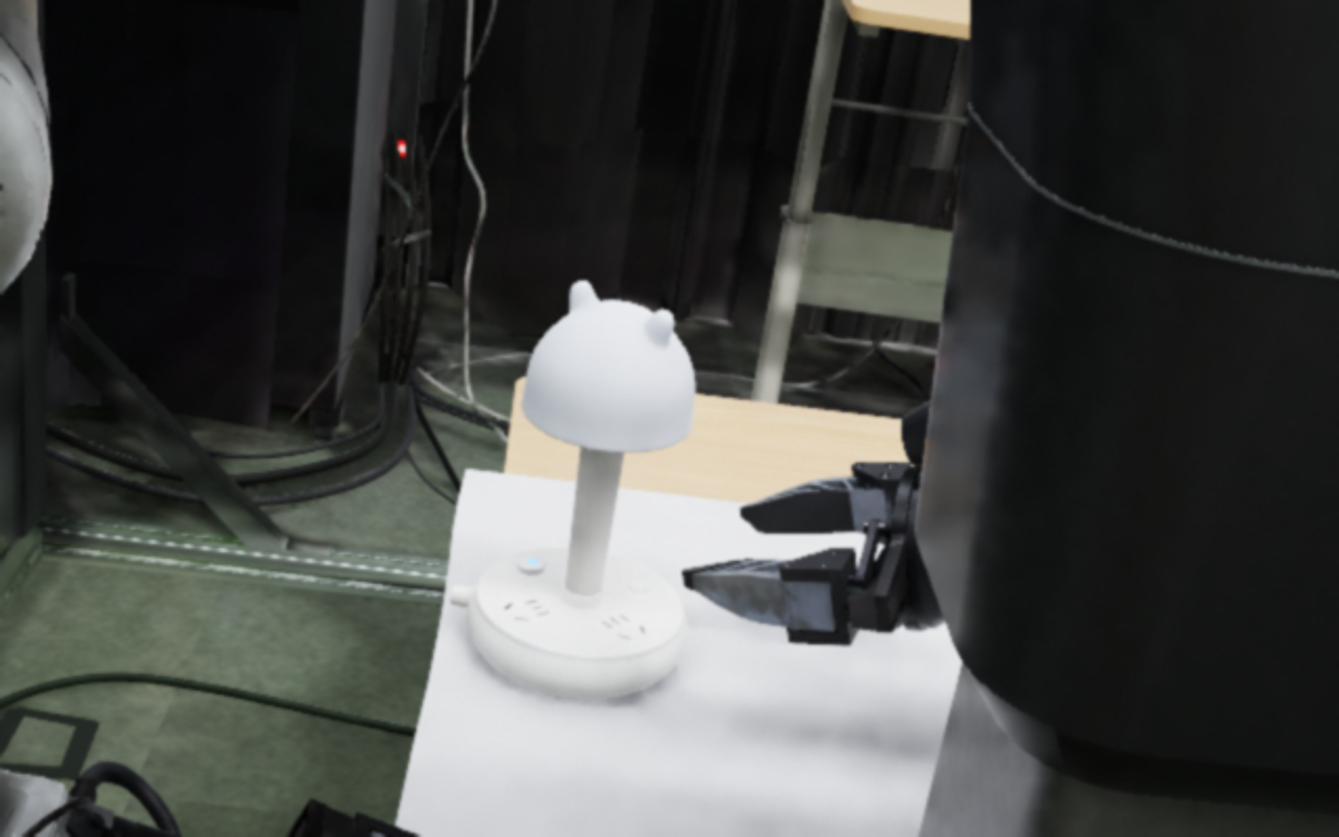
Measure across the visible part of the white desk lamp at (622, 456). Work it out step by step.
Physical span ≈ 20.7 cm
Edge pixels: (543, 692), (671, 314)
Span in pixels = sqrt((671 - 543)^2 + (692 - 314)^2) = 399 px
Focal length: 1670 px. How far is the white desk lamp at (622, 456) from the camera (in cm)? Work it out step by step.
Distance = focal length * physical span / span in pixels = 1670 * 20.7 / 399 = 86.6 cm
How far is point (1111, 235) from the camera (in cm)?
34.3
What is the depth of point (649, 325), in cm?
82.5
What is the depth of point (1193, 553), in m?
0.361
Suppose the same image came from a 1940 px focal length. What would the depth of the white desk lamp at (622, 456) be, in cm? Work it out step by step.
Distance = focal length * physical span / span in pixels = 1940 * 20.7 / 399 = 100.6 cm
